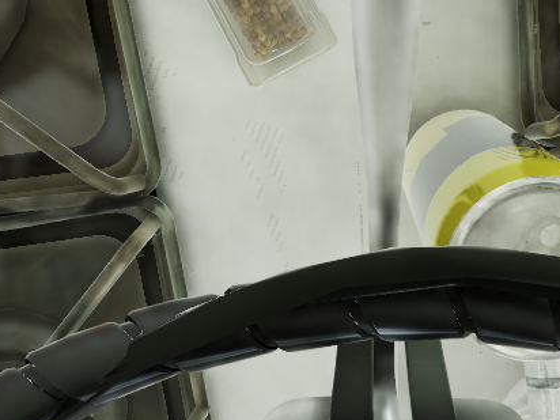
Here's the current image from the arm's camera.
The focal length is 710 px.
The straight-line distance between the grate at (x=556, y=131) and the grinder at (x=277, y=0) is 13 cm.
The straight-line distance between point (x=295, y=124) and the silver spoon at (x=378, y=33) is 20 cm.
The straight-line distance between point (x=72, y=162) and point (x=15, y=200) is 6 cm.
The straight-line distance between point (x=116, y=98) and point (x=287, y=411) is 26 cm.
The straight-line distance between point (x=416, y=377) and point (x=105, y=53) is 27 cm.
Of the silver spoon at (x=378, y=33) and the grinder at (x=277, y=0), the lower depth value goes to the silver spoon.
